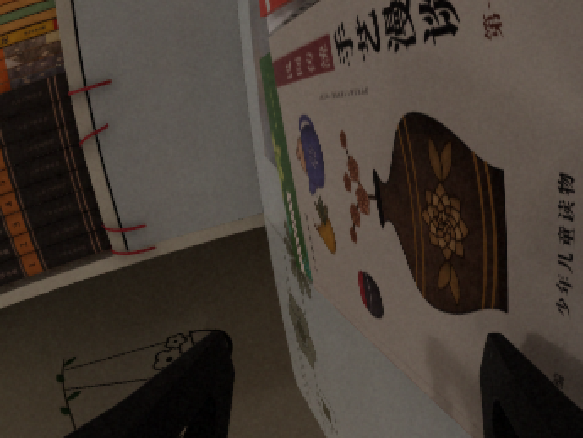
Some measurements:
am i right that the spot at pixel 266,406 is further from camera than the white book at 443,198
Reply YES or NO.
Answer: YES
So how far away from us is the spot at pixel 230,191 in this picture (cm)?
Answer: 55.3 centimetres
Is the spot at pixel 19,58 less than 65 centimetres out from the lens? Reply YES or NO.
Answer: YES
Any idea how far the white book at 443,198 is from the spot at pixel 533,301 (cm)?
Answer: 4.3 centimetres
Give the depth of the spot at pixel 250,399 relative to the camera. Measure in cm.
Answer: 180.8 centimetres
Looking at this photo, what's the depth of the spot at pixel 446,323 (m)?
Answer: 0.148 metres
